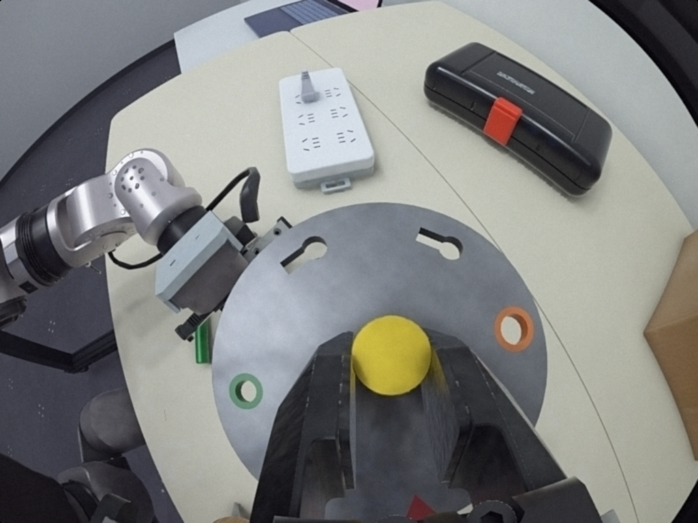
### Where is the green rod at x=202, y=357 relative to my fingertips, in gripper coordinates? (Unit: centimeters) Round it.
14 centimeters left, 10 centimeters down, 10 centimeters forward

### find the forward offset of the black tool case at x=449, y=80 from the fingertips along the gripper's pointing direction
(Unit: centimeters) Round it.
26 centimeters

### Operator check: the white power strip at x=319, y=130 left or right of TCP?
left

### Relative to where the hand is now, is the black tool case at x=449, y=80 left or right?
right

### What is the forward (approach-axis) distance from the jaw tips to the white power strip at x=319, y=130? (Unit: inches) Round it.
9 inches

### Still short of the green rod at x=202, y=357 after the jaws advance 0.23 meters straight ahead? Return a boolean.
false

